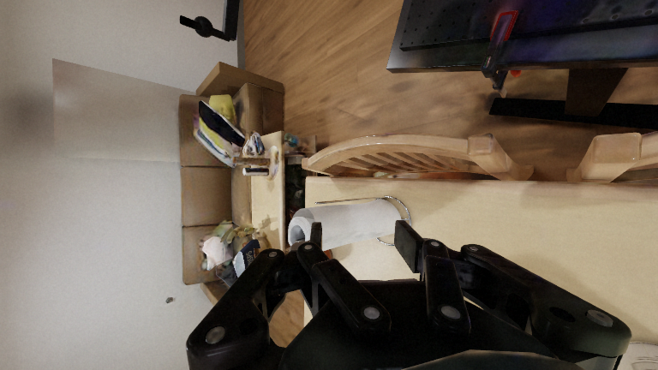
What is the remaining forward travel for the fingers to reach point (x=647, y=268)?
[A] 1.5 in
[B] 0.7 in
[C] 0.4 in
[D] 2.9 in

D

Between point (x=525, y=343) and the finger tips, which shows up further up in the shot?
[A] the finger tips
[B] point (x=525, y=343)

A

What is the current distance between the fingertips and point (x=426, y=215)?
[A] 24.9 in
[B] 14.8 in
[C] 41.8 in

B

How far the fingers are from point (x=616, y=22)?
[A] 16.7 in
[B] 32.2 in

A

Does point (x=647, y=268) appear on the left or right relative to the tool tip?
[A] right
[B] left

A

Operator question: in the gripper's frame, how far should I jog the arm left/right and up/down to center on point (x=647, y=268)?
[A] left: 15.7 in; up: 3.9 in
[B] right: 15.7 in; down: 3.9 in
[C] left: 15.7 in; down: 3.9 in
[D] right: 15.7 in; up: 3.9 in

B

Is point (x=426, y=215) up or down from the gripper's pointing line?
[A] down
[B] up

A

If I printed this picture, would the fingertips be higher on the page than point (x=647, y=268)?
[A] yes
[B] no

A

